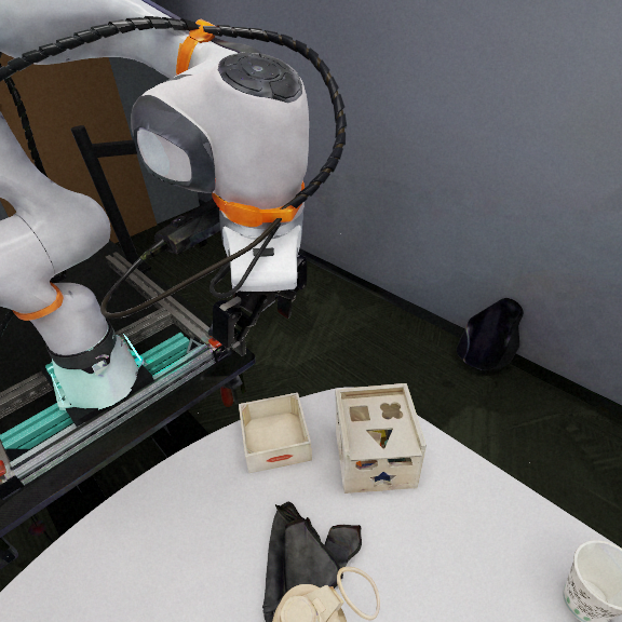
Estimate depth: the wooden shape sorter at (x=384, y=401). (Unit: mm)
Answer: 852 millimeters
The paper cup at (x=602, y=580) or the open wooden box at (x=272, y=420): which one is nearer the camera?
Answer: the paper cup
How wide must the gripper open to fit around the open wooden box at (x=272, y=420) (mm)?
Answer: 134 millimeters
